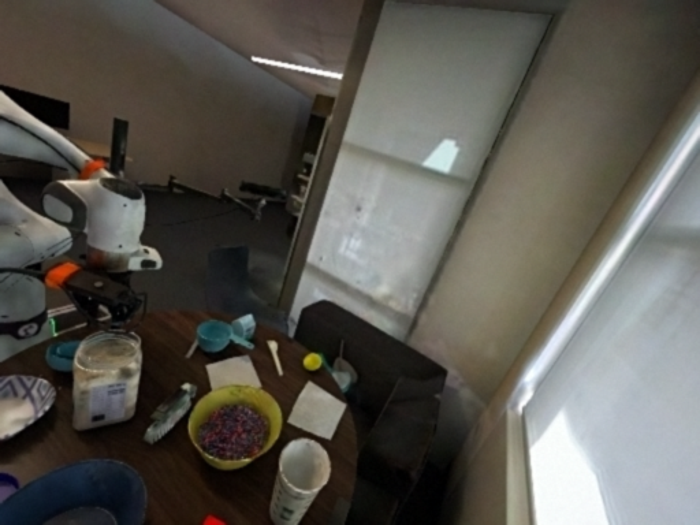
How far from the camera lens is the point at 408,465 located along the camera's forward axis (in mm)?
1071

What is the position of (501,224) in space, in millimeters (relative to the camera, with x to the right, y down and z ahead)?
(850, -212, 1612)

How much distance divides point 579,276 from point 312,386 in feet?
4.255

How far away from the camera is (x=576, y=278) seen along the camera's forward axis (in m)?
1.341

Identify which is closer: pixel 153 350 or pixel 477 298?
pixel 153 350

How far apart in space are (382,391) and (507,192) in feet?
4.417

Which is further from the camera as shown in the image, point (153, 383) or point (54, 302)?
point (54, 302)

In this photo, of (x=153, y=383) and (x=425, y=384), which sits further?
(x=425, y=384)

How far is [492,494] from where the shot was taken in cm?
103.9

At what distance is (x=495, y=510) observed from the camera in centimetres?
95.5

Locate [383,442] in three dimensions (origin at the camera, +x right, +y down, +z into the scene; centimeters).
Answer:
(13.5, 72.4, 115.4)

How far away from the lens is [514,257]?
1.600 meters

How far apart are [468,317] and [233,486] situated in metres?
1.554

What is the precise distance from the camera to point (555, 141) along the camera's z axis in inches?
57.14

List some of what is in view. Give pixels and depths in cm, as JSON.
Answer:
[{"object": "jar", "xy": [104, 412], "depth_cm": 52.3}, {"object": "white brush", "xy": [170, 416], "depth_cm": 56.4}, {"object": "blue ladle", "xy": [67, 365], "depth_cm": 58.5}, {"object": "white printed cup", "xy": [313, 460], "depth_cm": 52.1}, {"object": "yellow bowl", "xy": [267, 402], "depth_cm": 64.5}]

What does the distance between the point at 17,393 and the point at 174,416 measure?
27.4 cm

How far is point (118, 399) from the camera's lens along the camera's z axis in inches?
20.76

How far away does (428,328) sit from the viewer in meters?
1.884
